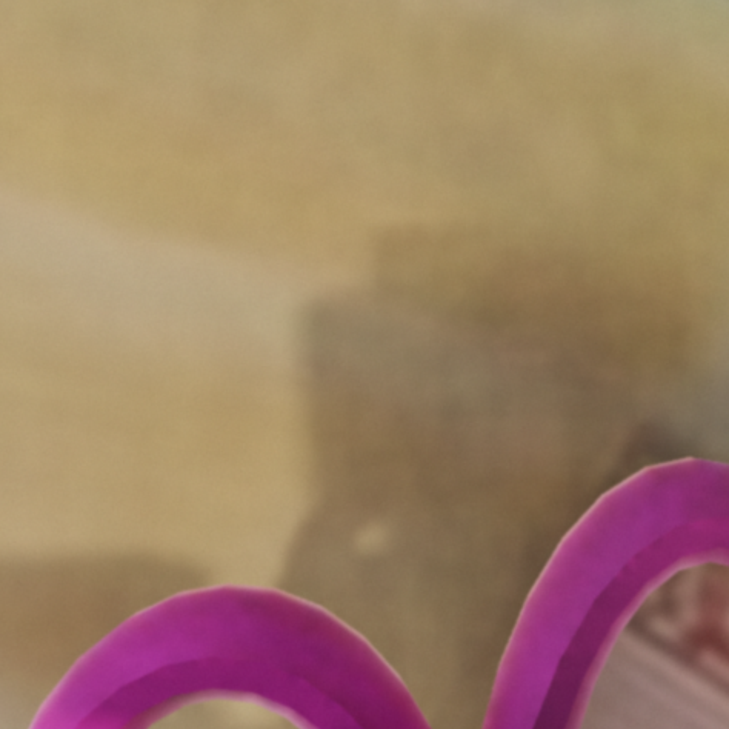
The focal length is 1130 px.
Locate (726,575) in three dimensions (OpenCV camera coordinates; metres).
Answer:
(0.052, 0.030, 0.157)

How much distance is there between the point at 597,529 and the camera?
9.2 cm

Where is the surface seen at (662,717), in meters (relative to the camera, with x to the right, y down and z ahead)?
(0.043, 0.050, 0.159)

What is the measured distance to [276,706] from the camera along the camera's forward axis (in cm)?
9.2

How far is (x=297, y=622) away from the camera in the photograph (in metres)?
0.09

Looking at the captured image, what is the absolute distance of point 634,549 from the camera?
88 mm

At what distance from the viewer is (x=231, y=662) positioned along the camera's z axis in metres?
0.09

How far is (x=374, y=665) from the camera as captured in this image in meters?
0.10

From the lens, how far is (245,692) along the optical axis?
91 millimetres

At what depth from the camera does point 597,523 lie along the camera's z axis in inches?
3.63

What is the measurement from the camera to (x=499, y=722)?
0.09m

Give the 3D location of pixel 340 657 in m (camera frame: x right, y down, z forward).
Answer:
(-0.002, 0.024, 0.093)
